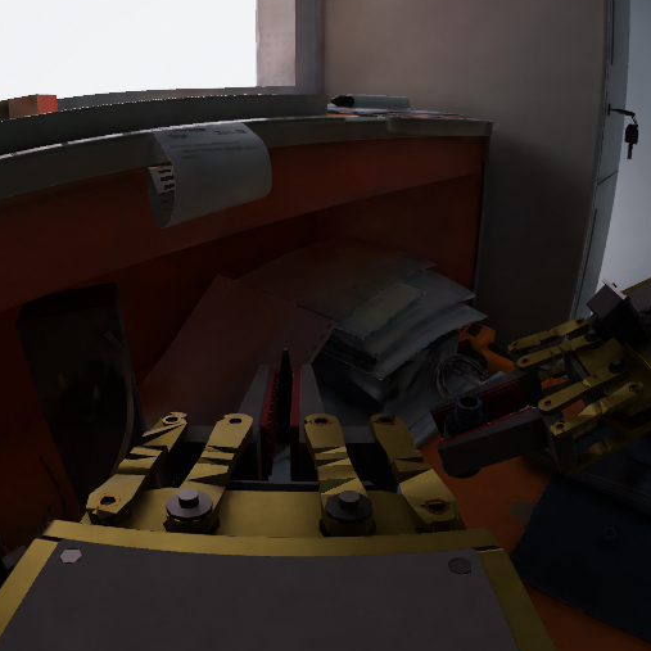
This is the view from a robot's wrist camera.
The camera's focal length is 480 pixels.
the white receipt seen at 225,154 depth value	23 cm
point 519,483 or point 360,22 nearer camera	point 519,483
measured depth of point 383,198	67 cm
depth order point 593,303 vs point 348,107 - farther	point 348,107
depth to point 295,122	30 cm
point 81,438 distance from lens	30 cm
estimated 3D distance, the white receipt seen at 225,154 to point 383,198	47 cm
